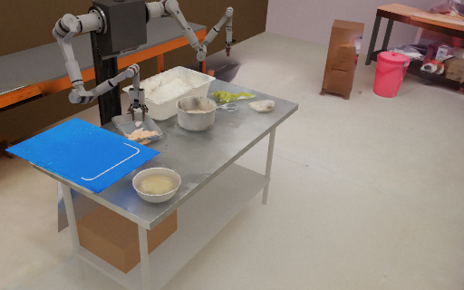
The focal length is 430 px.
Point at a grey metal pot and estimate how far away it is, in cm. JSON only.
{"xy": [201, 121], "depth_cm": 246.0}
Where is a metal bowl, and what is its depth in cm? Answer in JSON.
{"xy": [164, 183], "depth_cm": 197.9}
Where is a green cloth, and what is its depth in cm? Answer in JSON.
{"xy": [229, 97], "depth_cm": 286.2}
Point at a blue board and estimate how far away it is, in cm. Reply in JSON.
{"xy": [79, 149], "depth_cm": 207.8}
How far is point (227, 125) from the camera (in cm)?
258.1
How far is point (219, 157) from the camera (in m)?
2.273
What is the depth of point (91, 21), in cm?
242.8
